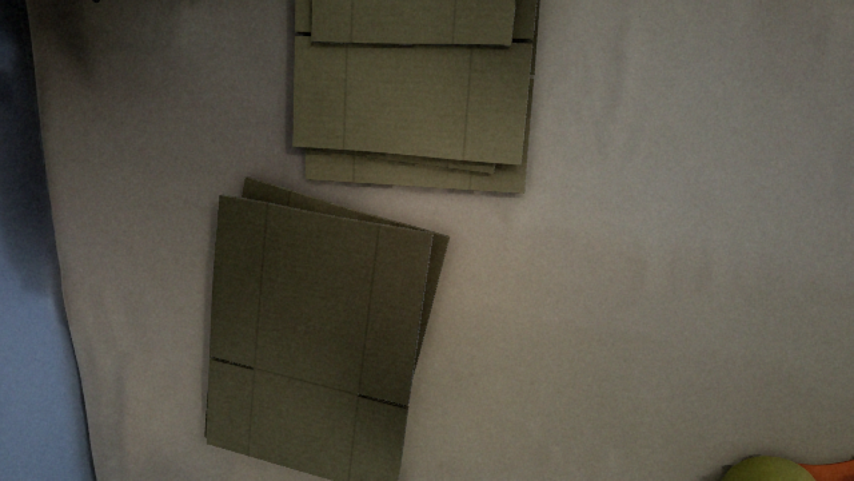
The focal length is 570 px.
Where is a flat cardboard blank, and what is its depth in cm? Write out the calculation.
Location: (423, 115)
Endpoints: (293, 90), (526, 104)
Apparent size = √((526 − 293)² + (104 − 90)²) = 233 px
Physical size ≈ 21.2 cm
Depth = focal length × physical size / apparent size = 570 × 21.2 / 233 = 51.9 cm
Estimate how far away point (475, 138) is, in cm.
49.5
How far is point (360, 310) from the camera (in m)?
0.536
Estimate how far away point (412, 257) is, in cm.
51.4
